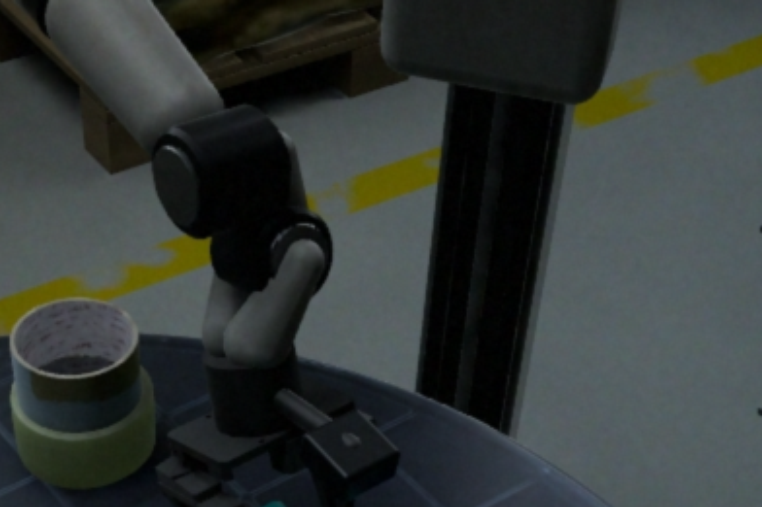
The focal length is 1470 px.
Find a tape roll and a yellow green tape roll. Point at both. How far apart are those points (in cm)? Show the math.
Tape roll: at (105, 327), depth ≈ 101.8 cm
Yellow green tape roll: at (35, 449), depth ≈ 99.5 cm
Offset in the image plane ≈ 9.6 cm
Depth offset = 101.8 - 99.5 = 2.3 cm
Straight-line distance = sqrt(offset in the image plane^2 + depth offset^2) = sqrt(9.6^2 + 2.3^2) = 9.9 cm
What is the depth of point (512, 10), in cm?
104.6
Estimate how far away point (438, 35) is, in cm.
107.7
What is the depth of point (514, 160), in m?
1.276
